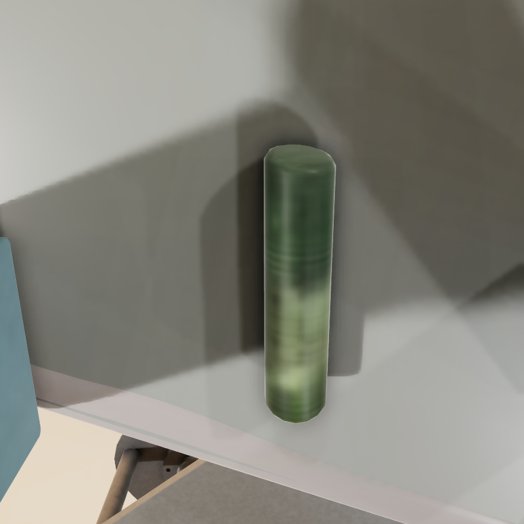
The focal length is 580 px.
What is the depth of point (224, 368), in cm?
8.1
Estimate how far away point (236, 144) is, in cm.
7.0
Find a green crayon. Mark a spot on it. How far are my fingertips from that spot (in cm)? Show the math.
Where the fingertips would meet: pixel (292, 341), depth ≈ 7.4 cm
Green crayon: pixel (303, 382), depth ≈ 7.2 cm
Ahead = object depth - fingertip depth = 7.2 - 7.4 = -0.2 cm
Right of the fingertips ≈ 0.1 cm
Down from the fingertips ≈ 0.5 cm
Total distance = sqrt(ahead^2 + right^2 + down^2) = sqrt((-0.2)^2 + 0.1^2 + 0.5^2) = 0.5 cm
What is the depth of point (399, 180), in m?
0.071
